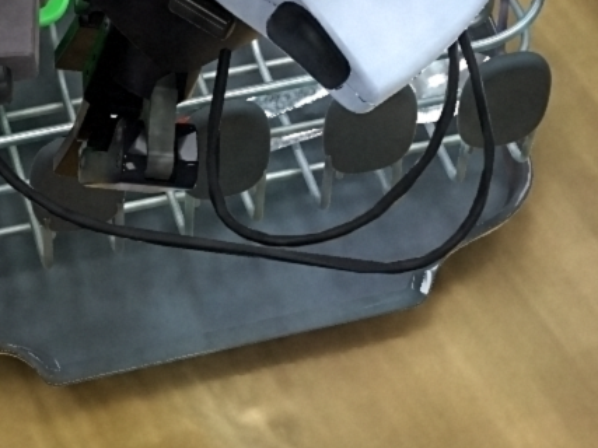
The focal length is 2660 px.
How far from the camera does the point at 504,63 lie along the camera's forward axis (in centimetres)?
109.1

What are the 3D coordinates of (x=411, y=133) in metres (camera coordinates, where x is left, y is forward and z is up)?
(-0.047, 1.112, 0.038)

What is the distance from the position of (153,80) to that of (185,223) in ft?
0.777

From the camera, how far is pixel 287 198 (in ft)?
3.933

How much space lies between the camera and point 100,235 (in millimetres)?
1182

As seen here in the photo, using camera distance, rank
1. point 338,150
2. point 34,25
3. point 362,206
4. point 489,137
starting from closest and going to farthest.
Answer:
point 34,25 → point 489,137 → point 338,150 → point 362,206

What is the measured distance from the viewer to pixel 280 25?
0.820 metres

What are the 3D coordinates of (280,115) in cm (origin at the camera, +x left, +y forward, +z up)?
(0.8, 119.2, 4.9)

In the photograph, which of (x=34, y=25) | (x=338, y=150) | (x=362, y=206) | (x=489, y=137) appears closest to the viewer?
(x=34, y=25)

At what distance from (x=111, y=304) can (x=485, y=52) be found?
229 mm

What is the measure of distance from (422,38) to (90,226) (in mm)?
122

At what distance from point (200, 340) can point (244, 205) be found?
0.264 ft

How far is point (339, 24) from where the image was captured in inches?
31.88

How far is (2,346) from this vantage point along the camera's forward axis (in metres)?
1.131

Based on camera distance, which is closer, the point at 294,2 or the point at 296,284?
the point at 294,2

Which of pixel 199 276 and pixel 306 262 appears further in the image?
pixel 199 276

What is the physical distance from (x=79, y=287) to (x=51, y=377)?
5.1cm

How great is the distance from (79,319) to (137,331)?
26 mm

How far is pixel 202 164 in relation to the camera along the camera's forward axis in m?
1.088

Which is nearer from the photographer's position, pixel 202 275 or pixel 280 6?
pixel 280 6

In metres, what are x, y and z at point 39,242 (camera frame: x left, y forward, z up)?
(0.111, 1.139, -0.008)

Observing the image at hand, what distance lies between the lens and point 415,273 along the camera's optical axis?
117.0 centimetres

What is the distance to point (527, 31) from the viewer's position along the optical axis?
3.880ft
